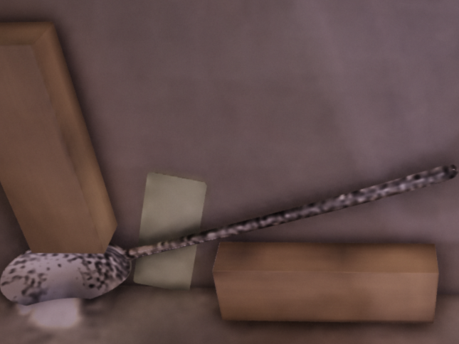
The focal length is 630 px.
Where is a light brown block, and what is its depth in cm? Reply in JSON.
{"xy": [279, 290], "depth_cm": 21.6}
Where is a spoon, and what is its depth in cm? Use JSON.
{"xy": [94, 271], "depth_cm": 23.4}
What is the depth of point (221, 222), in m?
0.218
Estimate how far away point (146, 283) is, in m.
0.237
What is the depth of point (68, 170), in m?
0.189
